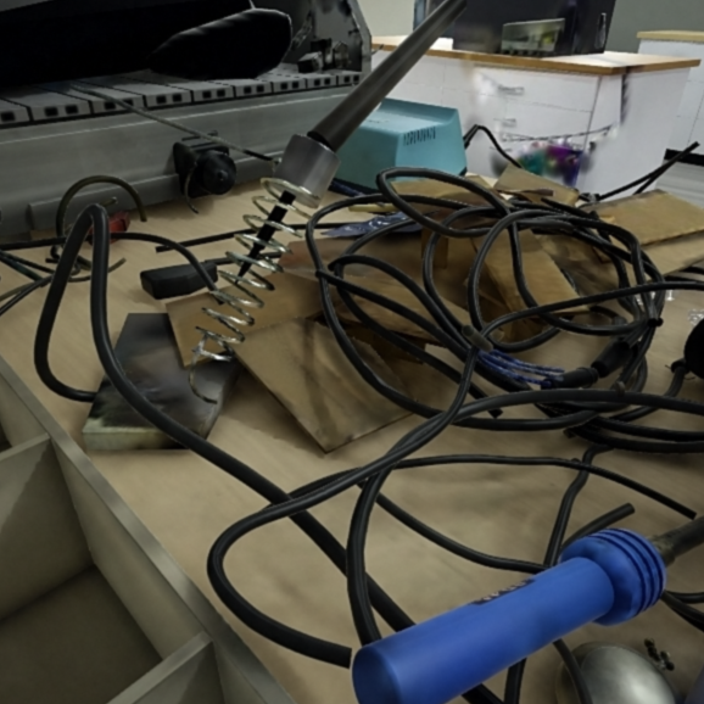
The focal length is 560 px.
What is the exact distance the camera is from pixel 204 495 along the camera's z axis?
0.852ft

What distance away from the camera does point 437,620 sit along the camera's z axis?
133 mm

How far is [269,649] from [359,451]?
0.109 m

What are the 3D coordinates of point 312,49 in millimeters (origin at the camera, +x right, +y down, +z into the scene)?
(-49, -376, 697)

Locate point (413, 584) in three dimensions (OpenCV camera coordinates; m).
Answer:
(0.024, 0.092, 0.222)

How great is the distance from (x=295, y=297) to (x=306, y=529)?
192 mm

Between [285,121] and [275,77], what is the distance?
0.181 ft

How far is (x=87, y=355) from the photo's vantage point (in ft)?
1.175

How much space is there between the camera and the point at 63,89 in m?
0.547

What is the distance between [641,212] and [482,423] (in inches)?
13.75

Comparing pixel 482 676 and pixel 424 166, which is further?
pixel 424 166

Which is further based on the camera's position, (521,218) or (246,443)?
(521,218)

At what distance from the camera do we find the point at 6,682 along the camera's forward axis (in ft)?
0.608

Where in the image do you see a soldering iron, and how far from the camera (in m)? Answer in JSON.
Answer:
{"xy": [394, 669], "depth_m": 0.117}

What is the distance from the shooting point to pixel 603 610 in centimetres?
16.1

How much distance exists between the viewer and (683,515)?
25.4 cm

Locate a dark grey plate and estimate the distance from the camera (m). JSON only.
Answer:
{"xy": [140, 353], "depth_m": 0.337}

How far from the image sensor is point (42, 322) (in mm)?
257

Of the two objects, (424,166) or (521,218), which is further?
(424,166)
